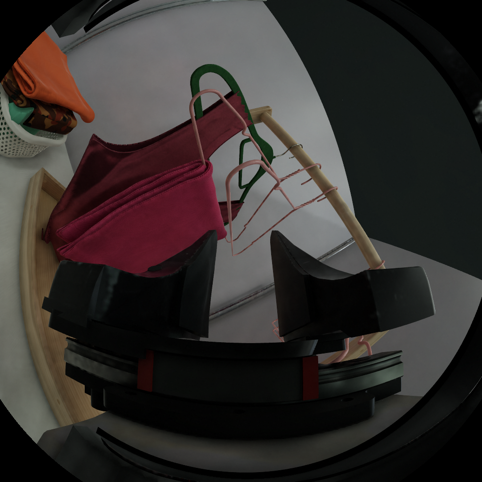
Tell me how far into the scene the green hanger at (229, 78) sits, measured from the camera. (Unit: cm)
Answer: Approximately 17.6 cm
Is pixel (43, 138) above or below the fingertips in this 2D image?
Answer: Above
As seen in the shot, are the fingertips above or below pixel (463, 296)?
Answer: Above
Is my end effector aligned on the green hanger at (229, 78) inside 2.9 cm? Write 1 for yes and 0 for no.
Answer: 0
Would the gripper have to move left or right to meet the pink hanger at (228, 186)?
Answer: Left
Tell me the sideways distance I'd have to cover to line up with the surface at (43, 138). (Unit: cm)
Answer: 38.5 cm to the left
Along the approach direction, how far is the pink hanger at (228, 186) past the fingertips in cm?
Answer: Approximately 2.6 cm
